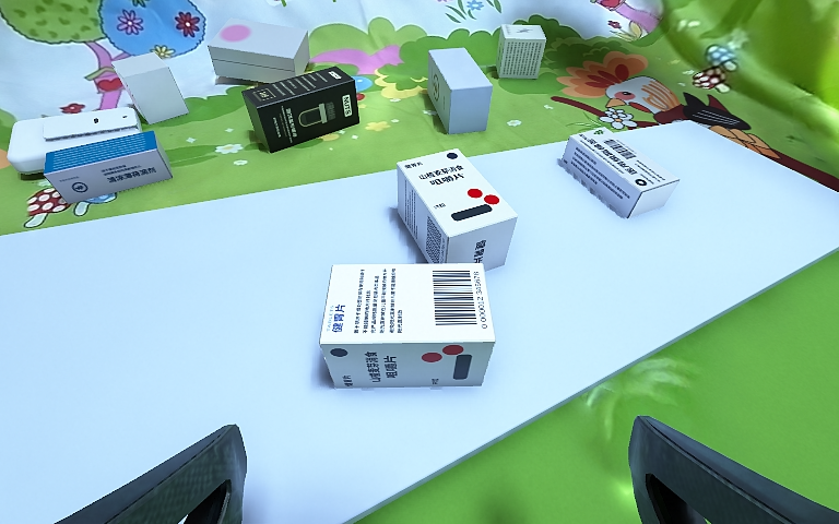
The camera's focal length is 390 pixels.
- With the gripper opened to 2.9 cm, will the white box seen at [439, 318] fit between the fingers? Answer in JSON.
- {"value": false}
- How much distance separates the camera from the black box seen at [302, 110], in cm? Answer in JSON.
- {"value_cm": 30.9}
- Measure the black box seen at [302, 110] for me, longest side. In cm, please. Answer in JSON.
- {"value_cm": 8.9}
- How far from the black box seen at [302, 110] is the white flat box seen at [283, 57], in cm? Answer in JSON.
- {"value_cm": 10.4}
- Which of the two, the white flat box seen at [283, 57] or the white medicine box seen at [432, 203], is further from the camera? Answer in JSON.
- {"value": "white flat box"}
